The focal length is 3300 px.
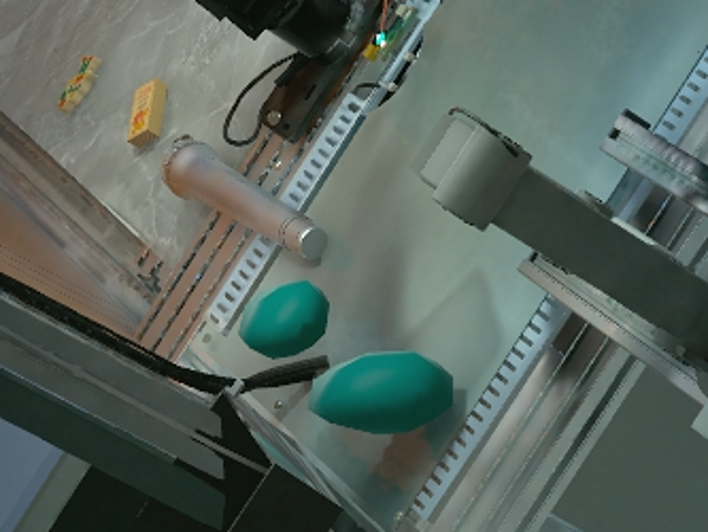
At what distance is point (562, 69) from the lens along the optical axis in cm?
253.0

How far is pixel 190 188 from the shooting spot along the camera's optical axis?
2.796 m

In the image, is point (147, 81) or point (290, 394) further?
point (147, 81)

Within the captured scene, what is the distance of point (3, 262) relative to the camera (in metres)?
2.797

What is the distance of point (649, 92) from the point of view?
2.431 m

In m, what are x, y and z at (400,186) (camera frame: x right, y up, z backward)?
(0.037, 0.064, -2.628)

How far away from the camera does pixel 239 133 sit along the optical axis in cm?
285.9

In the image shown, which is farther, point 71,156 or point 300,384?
point 71,156

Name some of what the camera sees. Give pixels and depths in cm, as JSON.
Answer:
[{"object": "small yellow block", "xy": [143, 120], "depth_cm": 296.0}]

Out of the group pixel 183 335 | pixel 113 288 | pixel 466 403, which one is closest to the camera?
pixel 466 403

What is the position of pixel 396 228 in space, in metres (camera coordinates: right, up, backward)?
(0.034, 0.029, -2.605)

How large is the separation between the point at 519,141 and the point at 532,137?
1.4 centimetres

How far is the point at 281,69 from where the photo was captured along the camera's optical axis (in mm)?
2851

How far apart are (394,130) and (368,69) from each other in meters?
0.100

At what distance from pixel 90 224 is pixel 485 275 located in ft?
2.264

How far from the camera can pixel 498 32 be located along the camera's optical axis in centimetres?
262.0

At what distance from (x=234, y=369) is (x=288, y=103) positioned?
0.243m

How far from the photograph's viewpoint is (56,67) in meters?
3.176
